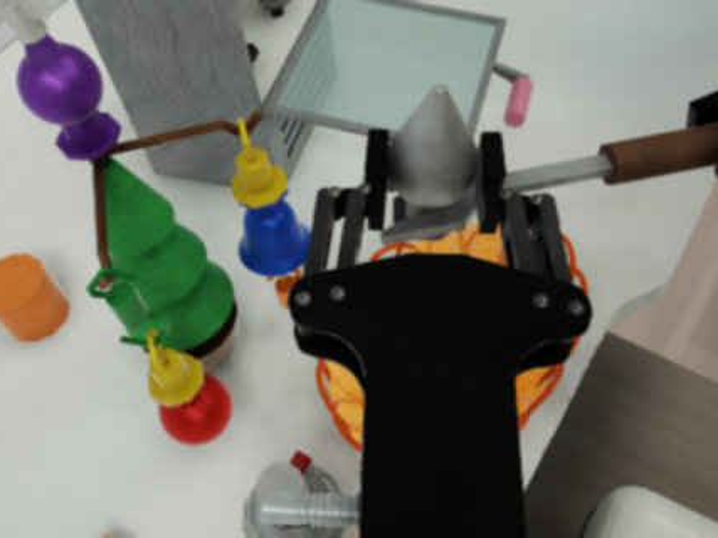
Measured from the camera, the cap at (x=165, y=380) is 13.1 inches away.
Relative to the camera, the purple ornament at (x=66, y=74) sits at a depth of 10.2 inches.
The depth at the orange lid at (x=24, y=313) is 16.8 inches.
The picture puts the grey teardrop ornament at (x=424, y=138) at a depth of 9.1 inches.
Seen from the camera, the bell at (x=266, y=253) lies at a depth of 14.4 inches.
